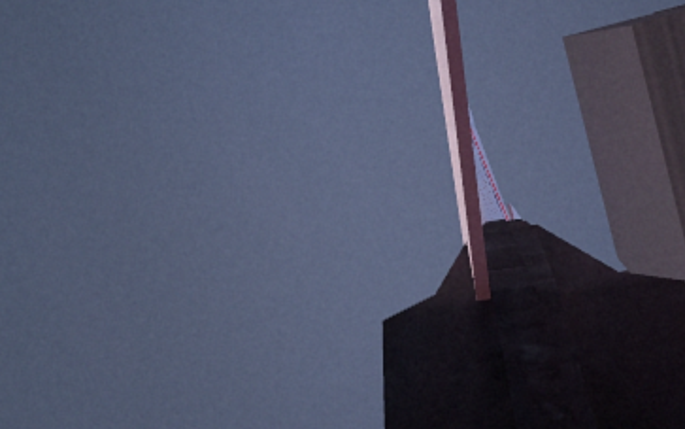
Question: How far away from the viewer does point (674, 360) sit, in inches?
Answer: 3.3 inches

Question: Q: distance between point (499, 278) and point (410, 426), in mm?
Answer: 24 millimetres

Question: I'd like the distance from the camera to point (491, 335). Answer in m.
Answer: 0.094 metres

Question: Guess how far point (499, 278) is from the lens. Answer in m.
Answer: 0.103 metres

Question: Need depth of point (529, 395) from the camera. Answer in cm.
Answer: 8.3 centimetres

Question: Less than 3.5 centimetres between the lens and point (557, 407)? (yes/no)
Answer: No

